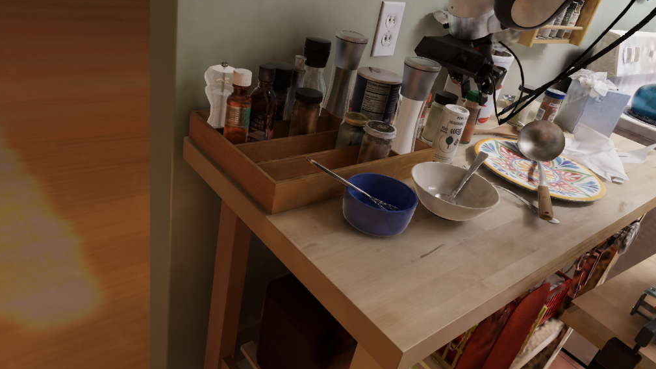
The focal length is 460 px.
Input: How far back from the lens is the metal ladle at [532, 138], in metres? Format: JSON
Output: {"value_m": 1.041}
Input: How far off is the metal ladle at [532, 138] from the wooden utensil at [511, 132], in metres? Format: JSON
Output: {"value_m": 0.113}
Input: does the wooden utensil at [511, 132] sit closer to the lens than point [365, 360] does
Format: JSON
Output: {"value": false}
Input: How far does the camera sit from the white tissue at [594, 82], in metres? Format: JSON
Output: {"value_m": 1.215}
